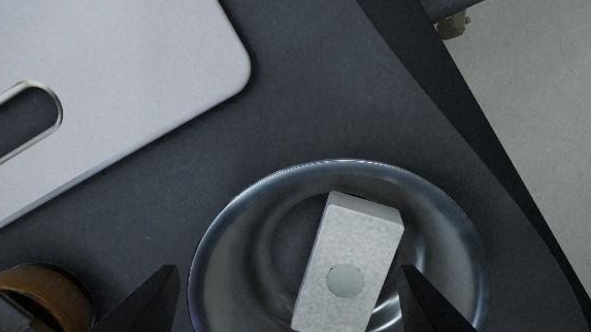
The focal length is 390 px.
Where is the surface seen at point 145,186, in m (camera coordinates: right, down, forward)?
(-0.077, 0.010, 0.206)

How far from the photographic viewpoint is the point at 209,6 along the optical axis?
0.173 metres

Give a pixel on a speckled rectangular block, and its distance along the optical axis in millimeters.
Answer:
(348, 266), 183 millimeters

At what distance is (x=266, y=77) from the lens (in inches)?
7.38

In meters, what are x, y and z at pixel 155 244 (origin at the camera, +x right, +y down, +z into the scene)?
(-0.076, 0.043, 0.215)

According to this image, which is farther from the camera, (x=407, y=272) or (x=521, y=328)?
(x=521, y=328)

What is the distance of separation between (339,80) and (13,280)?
18.4cm

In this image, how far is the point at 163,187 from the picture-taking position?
8.10 inches

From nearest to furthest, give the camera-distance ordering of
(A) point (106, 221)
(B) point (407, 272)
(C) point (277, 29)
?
(B) point (407, 272) → (C) point (277, 29) → (A) point (106, 221)

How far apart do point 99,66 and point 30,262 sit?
119 millimetres

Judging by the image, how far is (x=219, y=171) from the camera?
0.662 ft

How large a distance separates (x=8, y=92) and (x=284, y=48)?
0.425 feet

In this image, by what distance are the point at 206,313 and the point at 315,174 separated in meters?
0.081

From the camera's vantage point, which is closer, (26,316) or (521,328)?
(26,316)

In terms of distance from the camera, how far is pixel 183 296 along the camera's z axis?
22.4 cm

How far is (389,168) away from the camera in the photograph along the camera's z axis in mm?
149

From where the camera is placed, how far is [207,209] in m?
0.208

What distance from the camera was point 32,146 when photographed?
0.640ft
